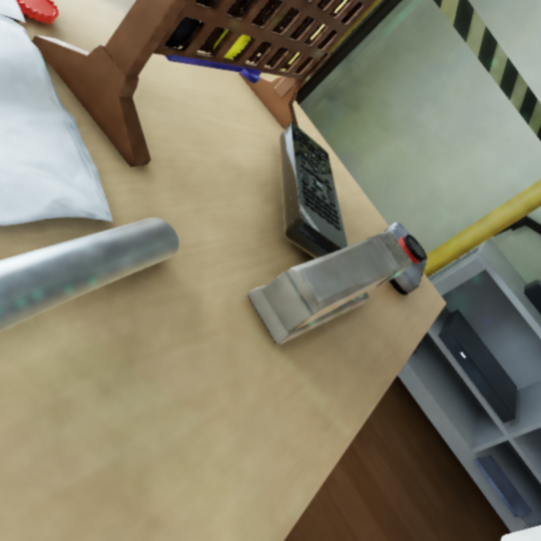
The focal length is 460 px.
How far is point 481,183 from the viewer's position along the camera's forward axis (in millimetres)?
1902

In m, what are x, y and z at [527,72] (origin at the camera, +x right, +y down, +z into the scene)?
(1.007, -0.777, 1.748)

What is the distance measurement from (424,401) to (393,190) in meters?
0.933

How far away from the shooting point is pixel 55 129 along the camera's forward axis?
0.233 meters

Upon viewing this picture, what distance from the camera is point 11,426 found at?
151mm

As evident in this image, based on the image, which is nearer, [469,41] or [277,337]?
[277,337]

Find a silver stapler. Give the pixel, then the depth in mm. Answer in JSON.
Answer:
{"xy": [341, 291], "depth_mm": 274}

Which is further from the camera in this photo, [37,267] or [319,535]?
[319,535]

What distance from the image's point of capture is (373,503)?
4.662ft

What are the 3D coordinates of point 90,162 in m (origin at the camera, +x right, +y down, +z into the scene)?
(-0.095, -0.057, 0.239)

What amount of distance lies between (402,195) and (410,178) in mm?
83

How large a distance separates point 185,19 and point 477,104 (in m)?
1.907

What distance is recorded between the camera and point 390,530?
1.406 meters

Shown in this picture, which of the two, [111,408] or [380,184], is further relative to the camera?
[380,184]

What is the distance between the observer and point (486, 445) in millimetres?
1686

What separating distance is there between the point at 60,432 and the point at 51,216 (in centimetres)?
9.2

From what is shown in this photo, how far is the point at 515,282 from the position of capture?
64.80 inches

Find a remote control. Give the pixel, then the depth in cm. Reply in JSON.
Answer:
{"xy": [317, 213], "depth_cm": 36.1}

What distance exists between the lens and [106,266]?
0.181 m
